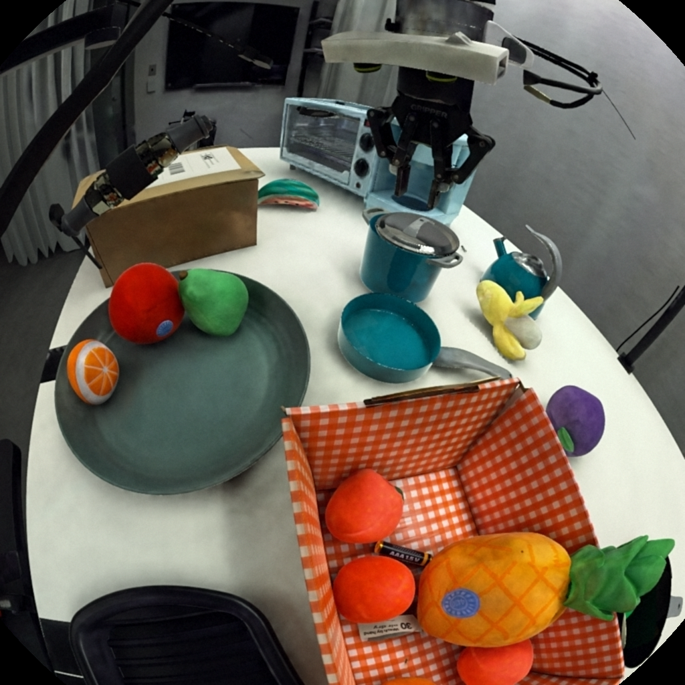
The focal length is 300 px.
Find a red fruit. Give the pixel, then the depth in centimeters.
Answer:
[374,506], 16.6 centimeters

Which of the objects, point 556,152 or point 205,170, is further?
point 556,152

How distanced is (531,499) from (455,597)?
9.3 centimetres

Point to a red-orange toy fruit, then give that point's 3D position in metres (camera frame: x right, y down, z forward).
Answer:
(370, 595), at (0.016, 0.142, 0.129)

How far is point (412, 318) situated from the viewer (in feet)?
1.197

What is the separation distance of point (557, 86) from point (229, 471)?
348 millimetres

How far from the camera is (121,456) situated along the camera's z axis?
0.633 ft

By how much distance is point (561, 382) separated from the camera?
35.2cm

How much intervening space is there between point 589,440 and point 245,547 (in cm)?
34.1

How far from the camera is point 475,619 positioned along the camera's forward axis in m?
0.106

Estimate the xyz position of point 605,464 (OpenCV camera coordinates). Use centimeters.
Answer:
(34.2, 15.9, 26.7)

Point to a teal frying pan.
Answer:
(388, 324)

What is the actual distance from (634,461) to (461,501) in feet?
1.100

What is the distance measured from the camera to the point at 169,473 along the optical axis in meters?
0.196

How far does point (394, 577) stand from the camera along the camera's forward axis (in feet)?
0.446

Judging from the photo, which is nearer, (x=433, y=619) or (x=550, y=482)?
(x=433, y=619)

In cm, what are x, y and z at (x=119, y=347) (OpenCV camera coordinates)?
(-23.7, 0.5, 26.2)

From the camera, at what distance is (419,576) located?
0.173m

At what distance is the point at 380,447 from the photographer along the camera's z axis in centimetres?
19.1

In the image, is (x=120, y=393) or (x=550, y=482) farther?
(x=120, y=393)

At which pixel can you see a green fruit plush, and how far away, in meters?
(203, 305), 0.261 meters

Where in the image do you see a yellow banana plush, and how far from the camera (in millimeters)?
(509, 338), 355 millimeters

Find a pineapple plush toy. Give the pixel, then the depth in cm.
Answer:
[479, 586], 11.4 cm
